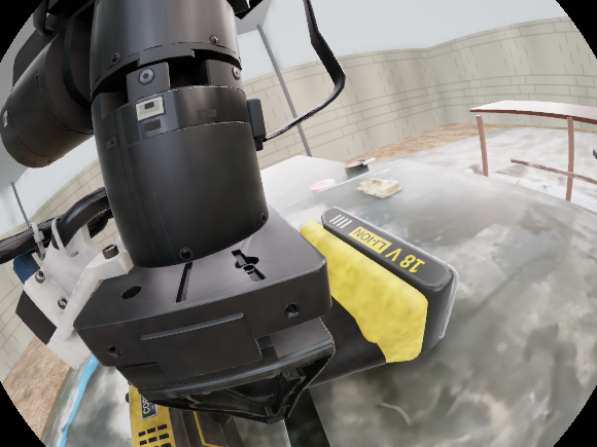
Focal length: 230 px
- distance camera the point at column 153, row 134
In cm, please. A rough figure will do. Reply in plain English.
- In camera coordinates, the point at column 153, row 134 has a depth of 5 cm.
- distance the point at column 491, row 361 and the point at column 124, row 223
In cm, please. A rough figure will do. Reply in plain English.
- From the point at column 491, row 361 to the point at column 124, row 223 it is 18 cm.
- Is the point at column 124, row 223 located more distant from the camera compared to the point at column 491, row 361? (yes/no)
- no
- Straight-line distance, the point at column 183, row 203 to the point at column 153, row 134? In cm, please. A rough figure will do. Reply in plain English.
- Straight-line distance, the point at column 183, row 203 to the point at column 153, row 134: 2 cm.
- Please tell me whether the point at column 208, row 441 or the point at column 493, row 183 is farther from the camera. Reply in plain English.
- Ranking the point at column 208, row 441 and the point at column 493, row 183 by depth, the farther comes out as the point at column 493, row 183.
